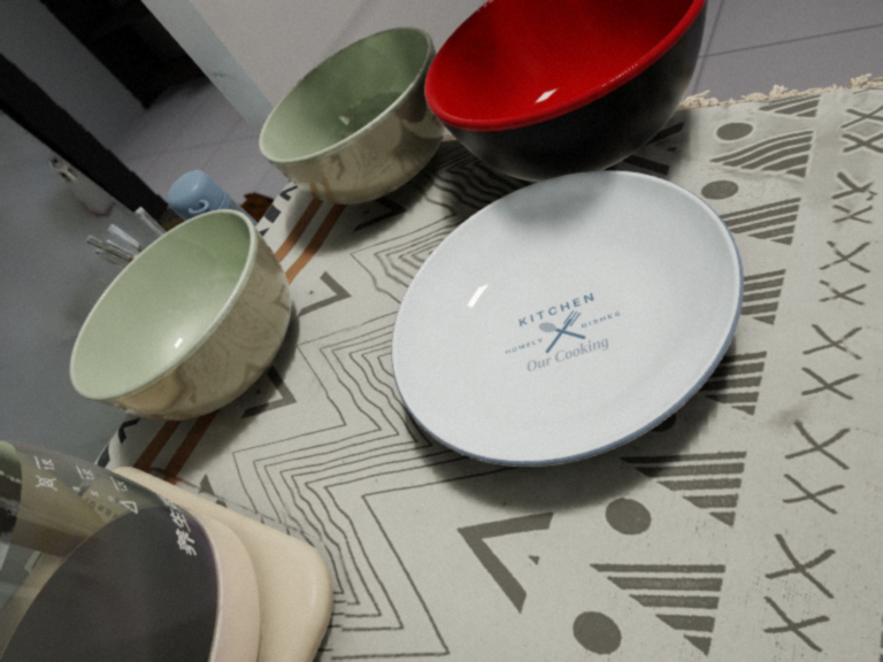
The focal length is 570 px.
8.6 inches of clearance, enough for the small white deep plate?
yes
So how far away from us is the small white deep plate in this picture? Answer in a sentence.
Seen from the camera, the small white deep plate lies at a depth of 12 inches.
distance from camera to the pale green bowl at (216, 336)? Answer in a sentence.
Seen from the camera, the pale green bowl at (216, 336) lies at a depth of 13 inches.
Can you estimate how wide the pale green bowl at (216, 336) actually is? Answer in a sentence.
The pale green bowl at (216, 336) measures 5 inches across.
